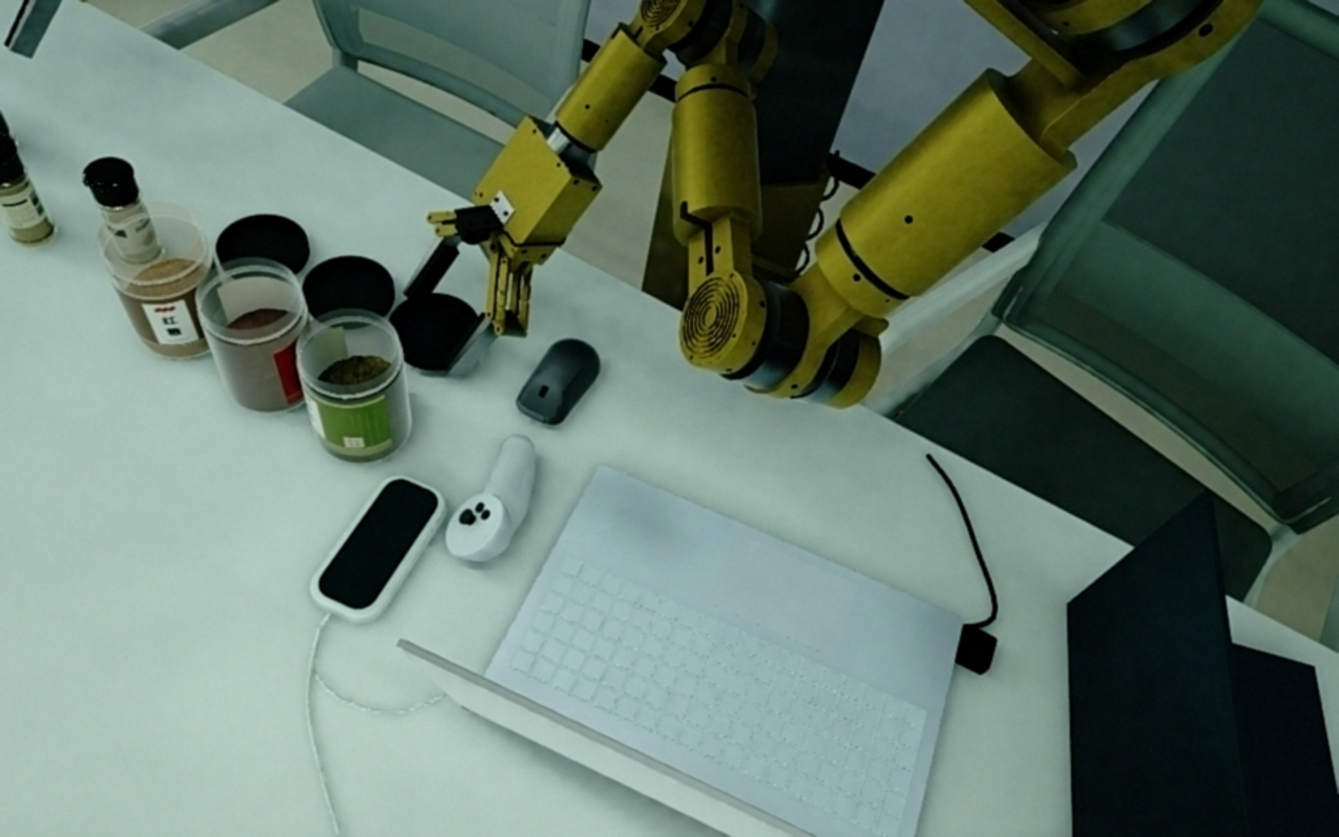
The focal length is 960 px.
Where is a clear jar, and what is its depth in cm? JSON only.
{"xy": [157, 272], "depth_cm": 78.5}
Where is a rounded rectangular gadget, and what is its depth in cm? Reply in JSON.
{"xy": [365, 595], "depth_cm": 76.0}
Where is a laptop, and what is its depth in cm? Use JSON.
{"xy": [789, 734], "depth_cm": 74.7}
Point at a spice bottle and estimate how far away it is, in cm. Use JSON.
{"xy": [21, 196], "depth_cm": 87.4}
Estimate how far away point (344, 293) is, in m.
0.943
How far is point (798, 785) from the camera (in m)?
0.726
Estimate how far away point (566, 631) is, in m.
0.766
